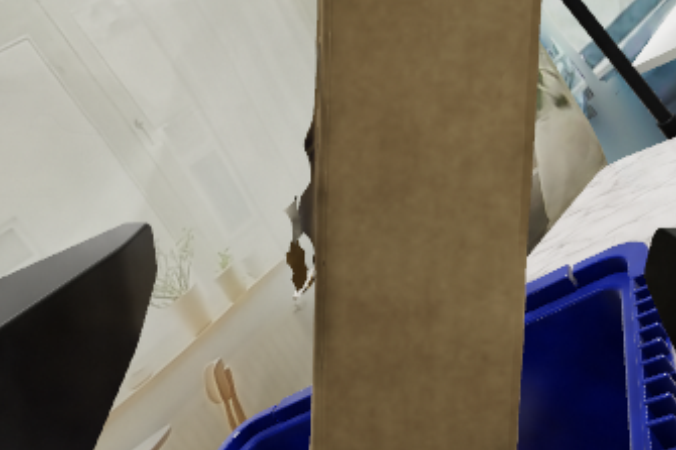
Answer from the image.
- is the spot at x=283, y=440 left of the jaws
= Yes.
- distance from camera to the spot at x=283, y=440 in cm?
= 40.6
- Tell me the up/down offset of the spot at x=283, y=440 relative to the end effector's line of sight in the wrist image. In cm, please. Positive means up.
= -25.7
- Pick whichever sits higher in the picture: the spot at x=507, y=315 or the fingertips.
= The fingertips.
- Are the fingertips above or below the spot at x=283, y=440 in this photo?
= Above.
